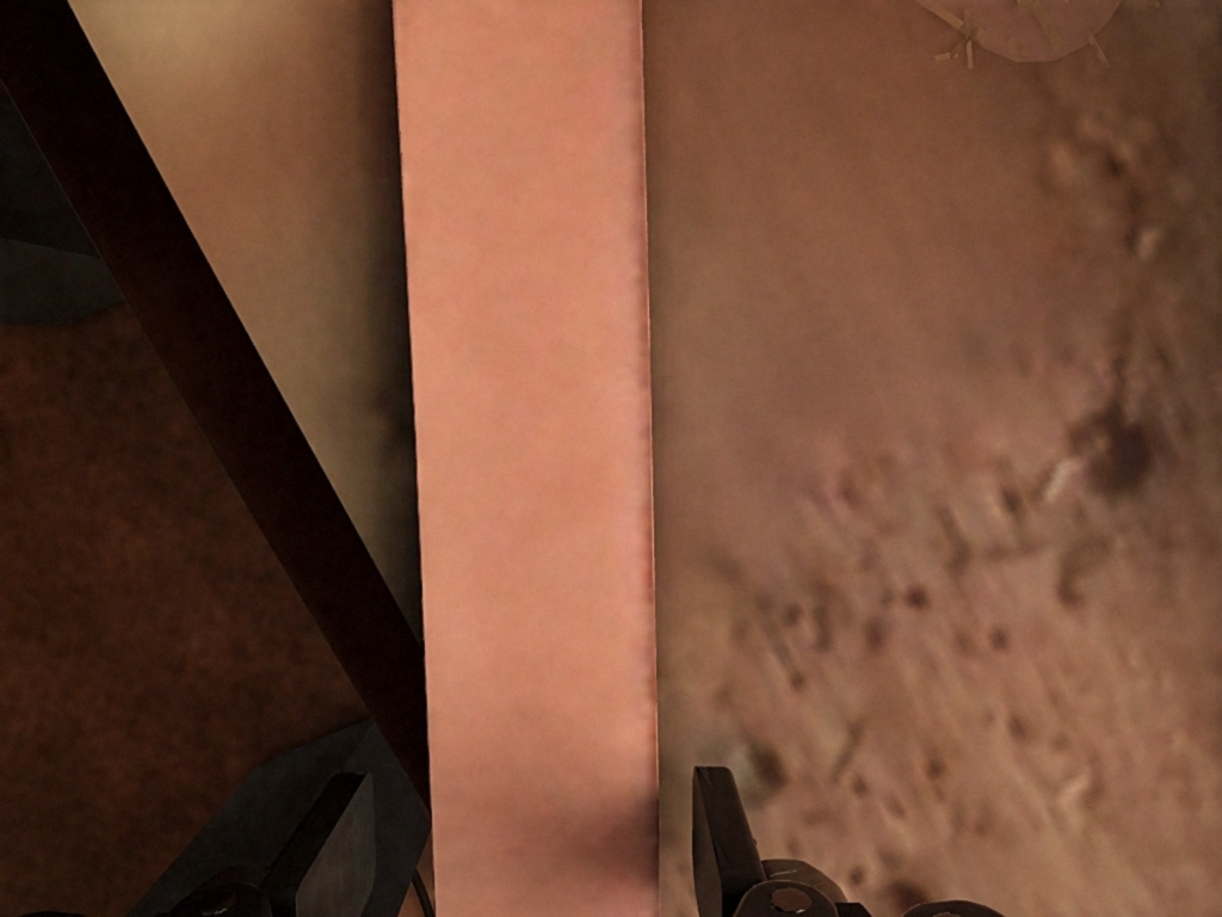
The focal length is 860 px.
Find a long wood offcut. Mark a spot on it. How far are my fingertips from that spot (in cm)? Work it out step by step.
Where the fingertips would meet: at (535, 811), depth: about 15.8 cm
Long wood offcut: at (506, 123), depth: about 13.4 cm
Ahead = object depth - fingertip depth = 13.4 - 15.8 = -2.4 cm
Right of the fingertips: about -0.2 cm
Down from the fingertips: about -11.7 cm
Distance = sqrt(ahead^2 + right^2 + down^2) = sqrt((-2.4)^2 + (-0.2)^2 + (-11.7)^2) = 11.9 cm
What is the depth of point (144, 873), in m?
0.903
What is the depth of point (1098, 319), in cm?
15.3
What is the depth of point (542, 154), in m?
0.134
